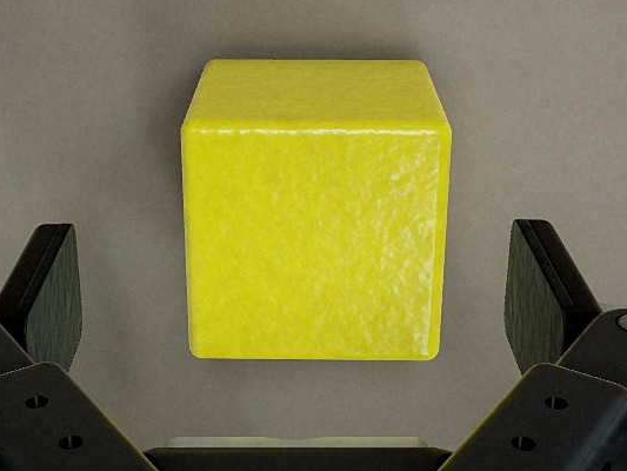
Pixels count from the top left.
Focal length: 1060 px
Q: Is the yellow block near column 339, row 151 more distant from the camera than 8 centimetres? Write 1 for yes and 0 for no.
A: 1
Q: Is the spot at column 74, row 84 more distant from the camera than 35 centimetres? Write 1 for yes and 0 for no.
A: 0
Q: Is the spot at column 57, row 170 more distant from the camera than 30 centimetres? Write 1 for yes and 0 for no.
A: 0
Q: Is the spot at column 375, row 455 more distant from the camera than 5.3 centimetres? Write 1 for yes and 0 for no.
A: 1
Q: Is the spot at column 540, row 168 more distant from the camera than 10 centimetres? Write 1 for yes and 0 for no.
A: 1
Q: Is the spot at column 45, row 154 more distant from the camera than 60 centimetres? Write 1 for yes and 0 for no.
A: 0
